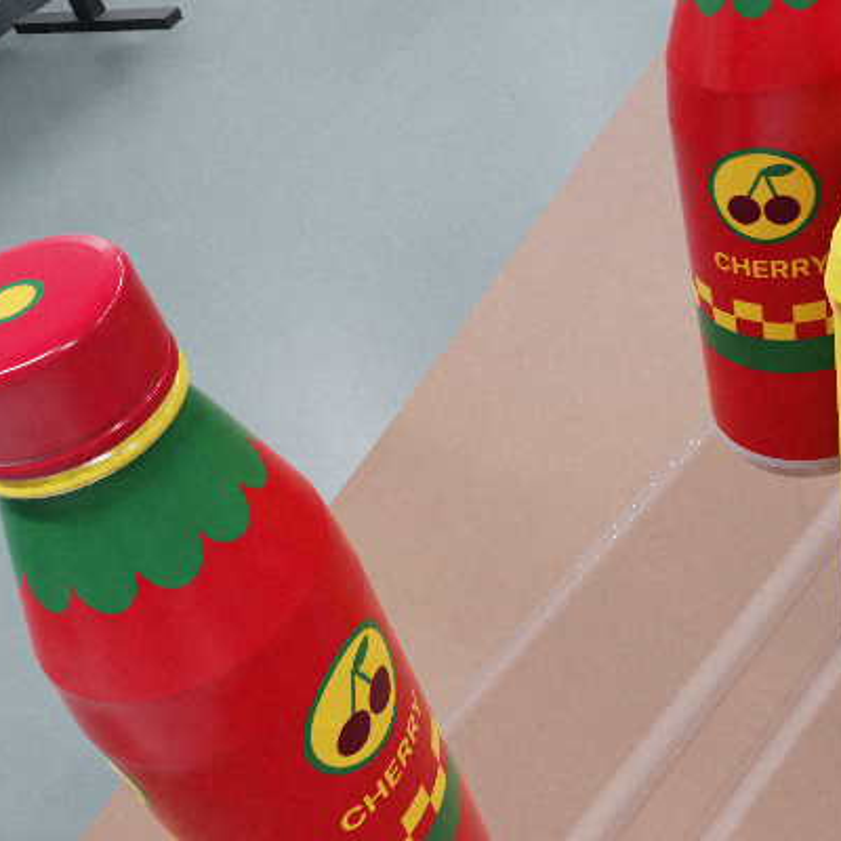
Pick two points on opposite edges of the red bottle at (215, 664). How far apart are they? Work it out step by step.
Real size ≈ 5.4 cm
Opposite edges: (88, 738), (367, 576)
Apparent size = √((367 − 88)² + (738 − 576)²) = 323 px
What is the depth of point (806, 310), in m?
0.305
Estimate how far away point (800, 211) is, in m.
0.285
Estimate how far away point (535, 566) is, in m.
0.533
